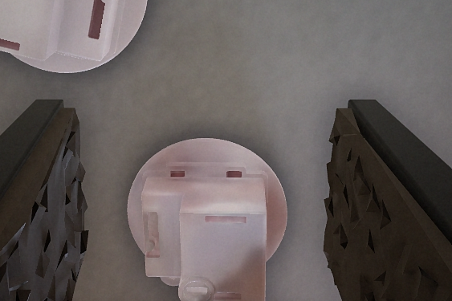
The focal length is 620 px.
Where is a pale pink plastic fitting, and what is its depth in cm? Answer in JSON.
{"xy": [189, 229], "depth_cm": 9.9}
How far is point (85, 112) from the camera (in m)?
0.11
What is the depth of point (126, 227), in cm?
12.1
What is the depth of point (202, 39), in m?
0.11
